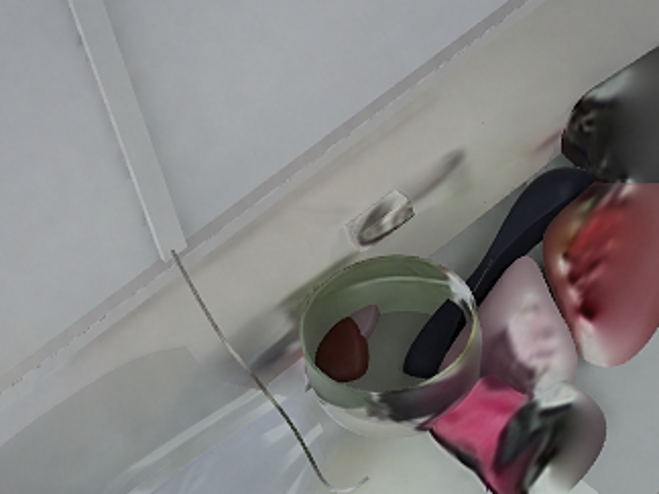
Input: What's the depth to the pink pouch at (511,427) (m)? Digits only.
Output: 2.93
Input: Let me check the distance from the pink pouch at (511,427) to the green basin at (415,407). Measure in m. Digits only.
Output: 0.15
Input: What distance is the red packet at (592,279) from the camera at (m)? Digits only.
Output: 3.07
